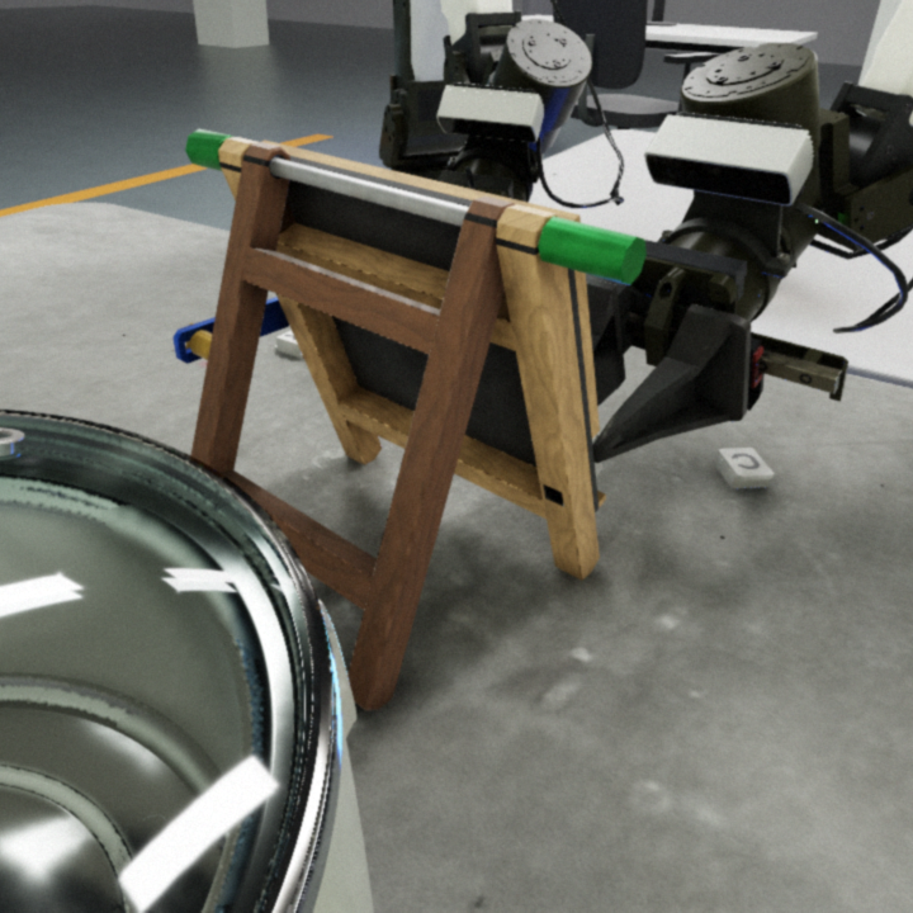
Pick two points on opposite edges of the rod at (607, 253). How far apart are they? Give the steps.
True span ≈ 3.3 cm
Opposite edges: (540, 237), (644, 263)
Span in the image = √((644 − 540)² + (263 − 237)²) = 107 px
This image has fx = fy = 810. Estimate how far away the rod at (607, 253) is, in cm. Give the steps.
Depth = focal length × true span / span in the image = 810 × 3.3 / 107 = 25.0 cm
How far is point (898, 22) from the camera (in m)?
0.413
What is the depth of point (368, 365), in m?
0.418
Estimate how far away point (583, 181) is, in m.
1.046
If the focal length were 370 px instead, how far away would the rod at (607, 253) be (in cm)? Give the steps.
Depth = focal length × true span / span in the image = 370 × 3.3 / 107 = 11.4 cm
